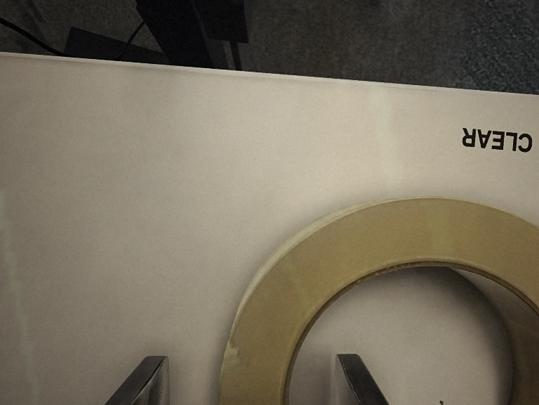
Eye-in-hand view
Reaching the spot at (130, 256) means the fingers travel 4.1 cm to the left, 3.5 cm up and 1.6 cm forward.
For the fingers to line up with the spot at (329, 143), the hand should shift 2.6 cm to the right.
Measured at the fingertips, my distance to the spot at (234, 268) is 3.6 cm.
Along the tool axis, the spot at (329, 143) sits beyond the tool tip by 1.7 cm.
